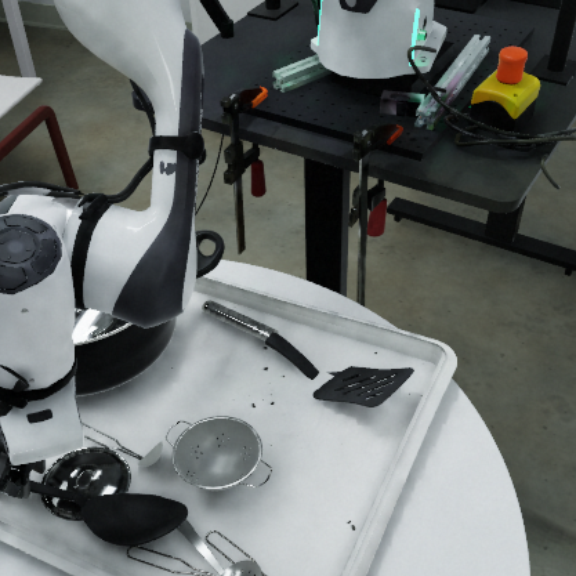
### Would you mind estimating how wide the emergency stop button at x=518, y=58 is?
I'd put it at 34 millimeters.

### Would you mind estimating how wide the small steel strainer is?
I'd put it at 97 millimeters.

### Depth estimate for the small steel strainer, please.
Its depth is about 882 millimeters.

### Next, the distance between the small steel strainer at x=218, y=463 and the black utensil at x=122, y=521.
Just about 123 millimeters.

